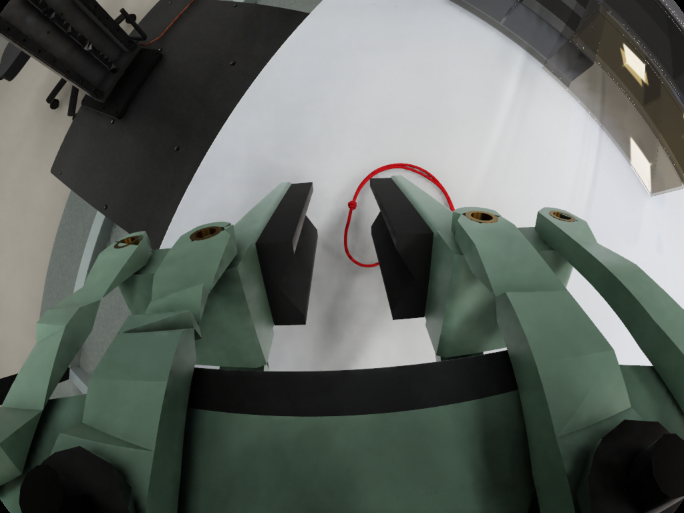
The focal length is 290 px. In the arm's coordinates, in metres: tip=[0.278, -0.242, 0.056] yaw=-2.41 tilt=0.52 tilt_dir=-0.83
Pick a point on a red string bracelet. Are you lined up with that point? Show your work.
Red string bracelet: pixel (351, 203)
Where the gripper would land: (344, 223)
Gap right in the image ≈ 0.003 m
Gap up in the image ≈ 0.007 m
Image right, in the arm's axes = (cos(yaw), sin(yaw)) = (cos(-2.41), sin(-2.41)) = (-0.744, -0.668)
Image up, in the arm's axes = (-sin(yaw), cos(yaw)) = (0.668, -0.744)
Move = gap right * image right + gap up * image up = 0.003 * (-0.744, -0.668) + 0.007 * (0.668, -0.744) = (0.002, -0.007) m
Goal = tip + move = (0.278, -0.242) + (0.002, -0.007) = (0.280, -0.249) m
Distance to move = sqrt(0.002^2 + (-0.007)^2) = 0.007 m
Lined up (within 0.02 m)? 0.007 < 0.02, so yes
